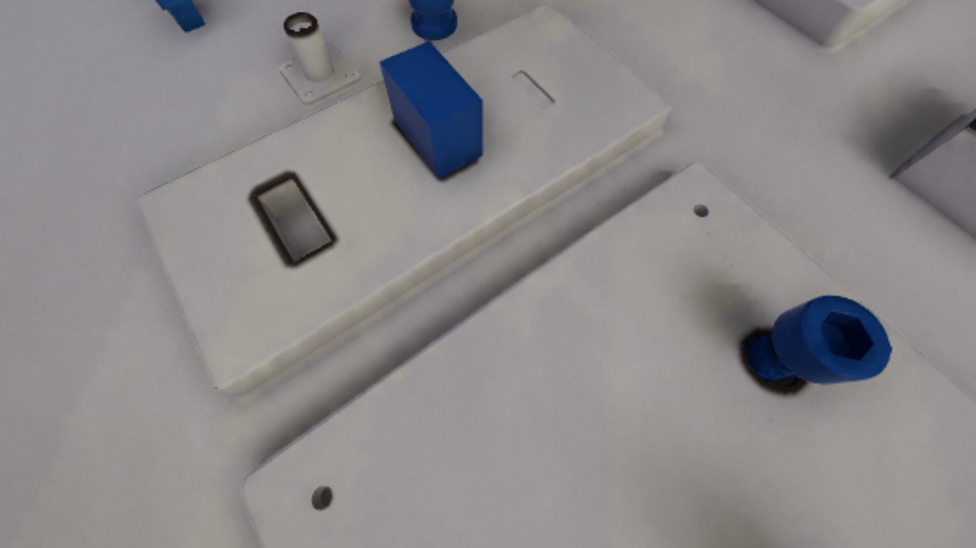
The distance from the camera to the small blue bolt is 62 mm.
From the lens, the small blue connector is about 126 mm away.
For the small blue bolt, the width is 13 mm.
